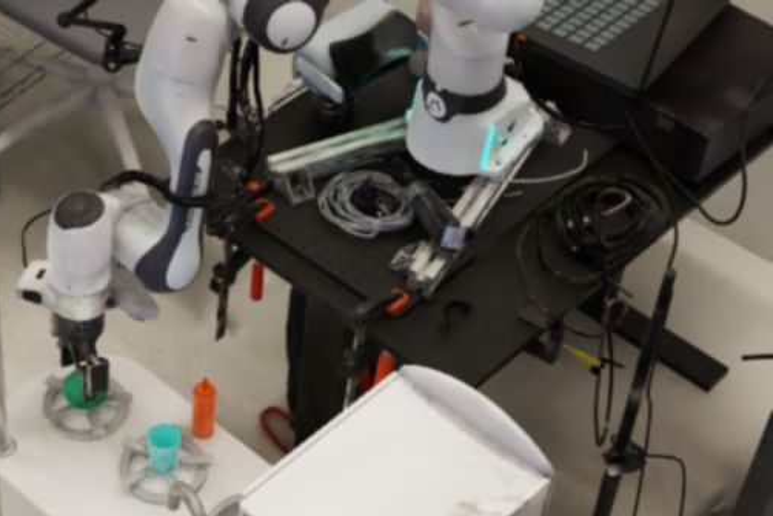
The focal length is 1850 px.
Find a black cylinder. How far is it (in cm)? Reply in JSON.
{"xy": [430, 205], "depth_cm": 269.2}
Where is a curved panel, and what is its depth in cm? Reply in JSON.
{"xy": [488, 412], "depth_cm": 231.5}
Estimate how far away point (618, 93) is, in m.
2.879
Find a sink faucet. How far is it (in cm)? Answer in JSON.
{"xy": [200, 515], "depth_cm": 251.9}
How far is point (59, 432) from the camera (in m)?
2.793
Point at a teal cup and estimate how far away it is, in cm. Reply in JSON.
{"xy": [163, 452], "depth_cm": 269.4}
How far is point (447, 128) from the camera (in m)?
2.728
